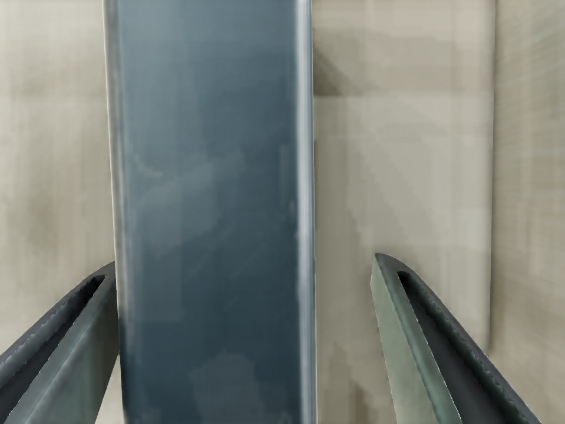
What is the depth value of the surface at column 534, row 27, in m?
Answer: 0.116 m
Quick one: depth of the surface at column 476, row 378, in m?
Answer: 0.071 m
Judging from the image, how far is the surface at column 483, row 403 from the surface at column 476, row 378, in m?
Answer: 0.005 m
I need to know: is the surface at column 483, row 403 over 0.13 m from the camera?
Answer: no
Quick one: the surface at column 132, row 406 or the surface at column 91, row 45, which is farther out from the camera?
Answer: the surface at column 91, row 45
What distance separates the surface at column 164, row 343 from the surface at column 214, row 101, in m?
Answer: 0.040 m
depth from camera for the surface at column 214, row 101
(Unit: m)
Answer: 0.072 m
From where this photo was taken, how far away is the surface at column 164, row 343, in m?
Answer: 0.075 m
